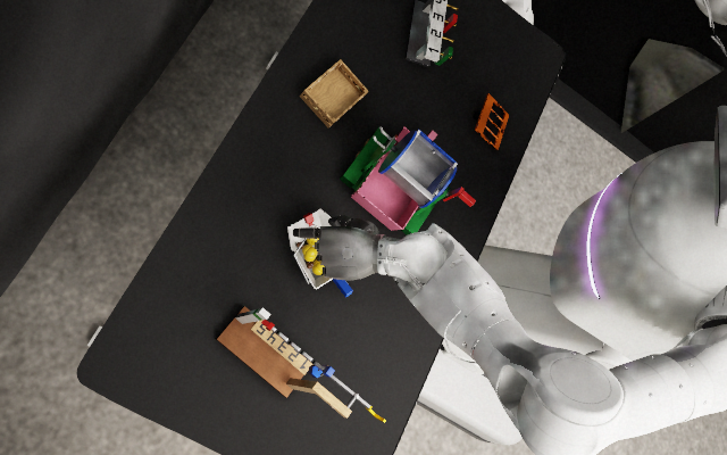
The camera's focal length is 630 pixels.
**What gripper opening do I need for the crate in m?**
0.12

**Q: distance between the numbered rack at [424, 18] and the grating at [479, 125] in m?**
0.28

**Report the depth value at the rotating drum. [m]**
1.29

